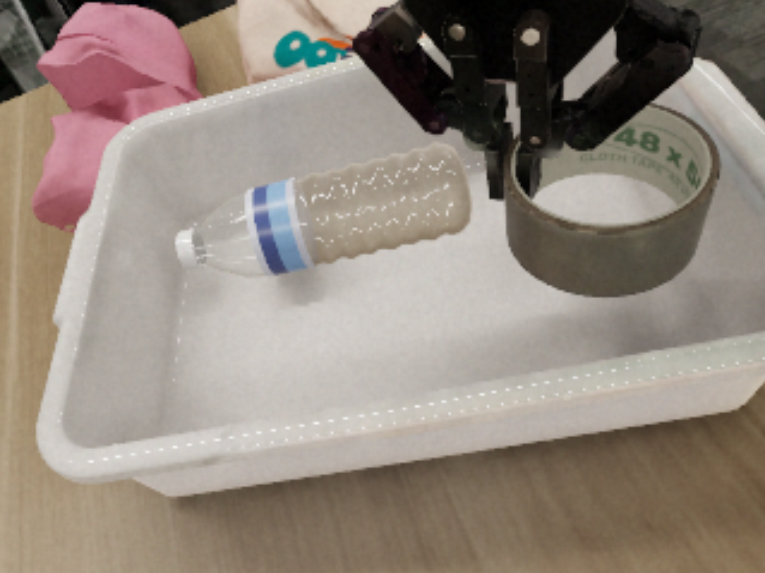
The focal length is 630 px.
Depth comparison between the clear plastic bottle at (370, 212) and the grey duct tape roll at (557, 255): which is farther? the clear plastic bottle
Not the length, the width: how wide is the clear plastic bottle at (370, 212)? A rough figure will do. 2 inches
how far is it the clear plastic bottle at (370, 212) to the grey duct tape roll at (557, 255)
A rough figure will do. 5 inches
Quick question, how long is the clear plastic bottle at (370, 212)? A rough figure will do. 7 inches
